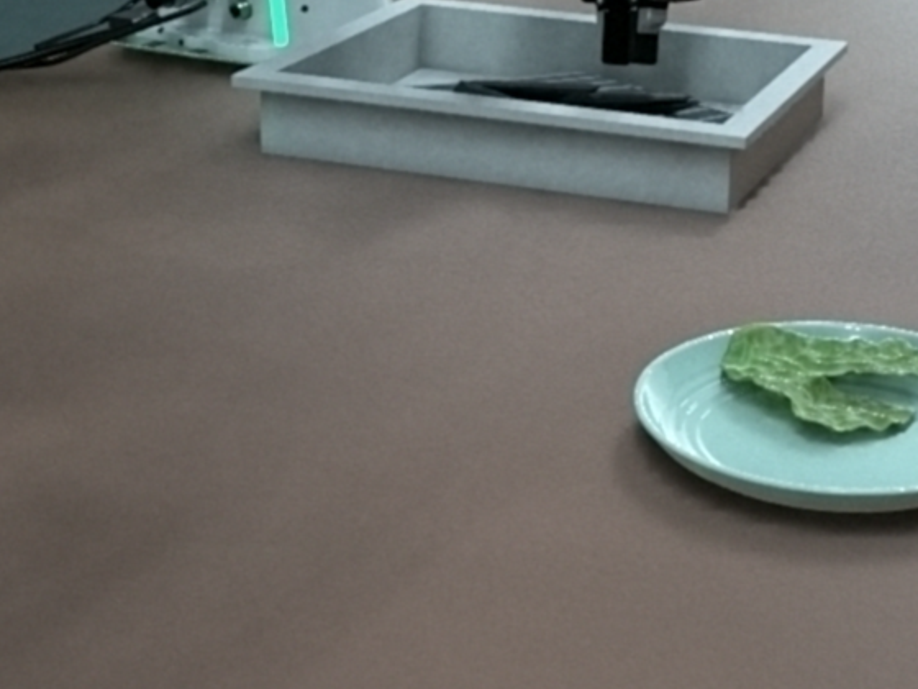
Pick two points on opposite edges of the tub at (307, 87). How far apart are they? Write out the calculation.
Real size ≈ 40.5 cm
Edge pixels: (244, 70), (809, 130)
Size in the image = √((809 - 244)² + (130 - 70)²) = 568 px
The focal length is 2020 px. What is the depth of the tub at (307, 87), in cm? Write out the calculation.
Depth = focal length · real size / size in the image = 2020 · 40.5 / 568 = 144.0 cm
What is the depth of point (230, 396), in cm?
102.3
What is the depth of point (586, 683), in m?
0.778
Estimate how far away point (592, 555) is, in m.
0.876
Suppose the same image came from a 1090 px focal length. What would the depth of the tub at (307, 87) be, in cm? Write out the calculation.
Depth = focal length · real size / size in the image = 1090 · 40.5 / 568 = 77.7 cm
